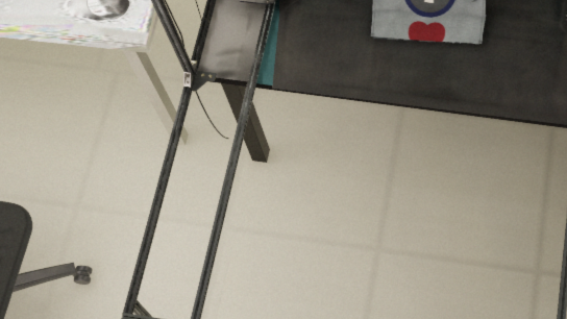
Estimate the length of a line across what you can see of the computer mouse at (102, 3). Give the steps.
Physical size ≈ 12.0 cm
Edge pixels: (86, 2), (129, 7)
Size in the image = sqrt((129 - 86)^2 + (7 - 2)^2) = 43 px
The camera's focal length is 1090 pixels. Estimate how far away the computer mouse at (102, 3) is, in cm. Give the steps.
Depth = focal length * physical size / size in the image = 1090 * 12.0 / 43 = 304.2 cm
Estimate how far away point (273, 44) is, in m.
2.94
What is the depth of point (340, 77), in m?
2.88
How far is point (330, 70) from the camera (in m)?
2.90
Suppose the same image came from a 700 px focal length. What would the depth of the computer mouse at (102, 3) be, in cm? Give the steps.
Depth = focal length * physical size / size in the image = 700 * 12.0 / 43 = 195.3 cm
